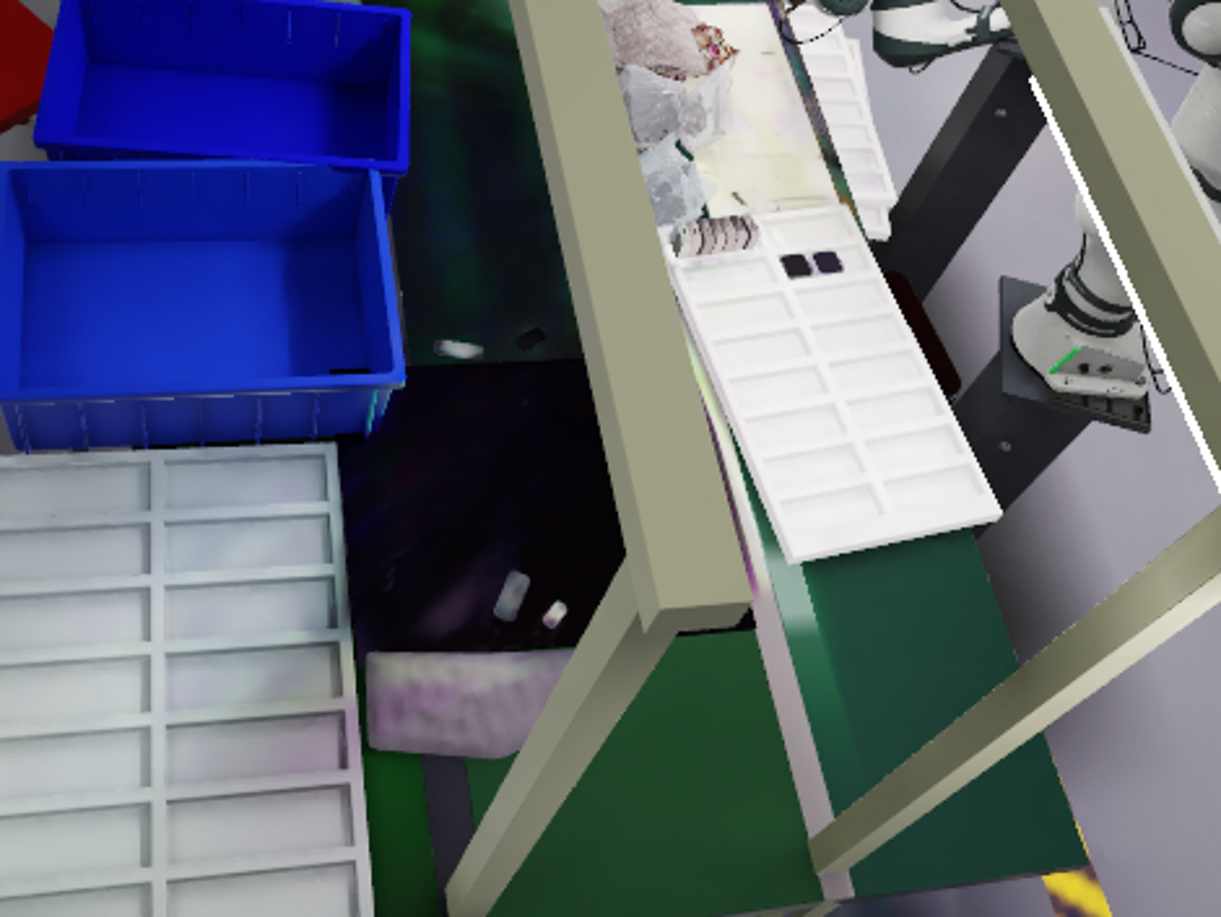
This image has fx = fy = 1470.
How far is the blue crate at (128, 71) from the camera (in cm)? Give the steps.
Actual span ≈ 52.0 cm
Edge pixels: (49, 53), (407, 116)
Span in the image = sqrt((407 - 49)^2 + (116 - 53)^2) = 364 px
Distance from the camera = focal length * actual span / span in the image = 1470 * 52.0 / 364 = 210.0 cm
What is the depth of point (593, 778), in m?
1.810
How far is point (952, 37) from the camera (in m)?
1.963
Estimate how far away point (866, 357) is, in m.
2.238
